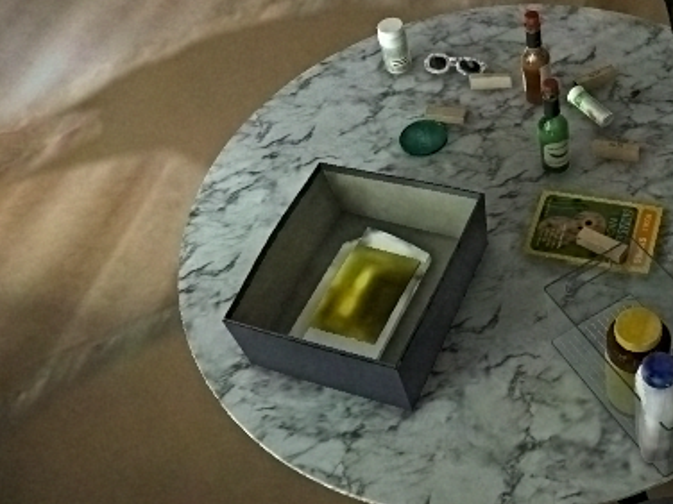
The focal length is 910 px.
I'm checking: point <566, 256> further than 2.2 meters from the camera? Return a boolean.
false

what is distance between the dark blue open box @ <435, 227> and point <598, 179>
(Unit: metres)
0.27 meters

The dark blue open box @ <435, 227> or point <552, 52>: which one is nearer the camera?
the dark blue open box @ <435, 227>

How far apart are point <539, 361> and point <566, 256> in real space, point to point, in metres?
0.18 meters

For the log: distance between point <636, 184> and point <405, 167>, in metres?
0.38 meters

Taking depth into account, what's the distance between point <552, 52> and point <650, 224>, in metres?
0.45 meters

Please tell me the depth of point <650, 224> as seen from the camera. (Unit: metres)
1.33 meters

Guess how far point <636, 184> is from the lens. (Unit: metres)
1.39 meters

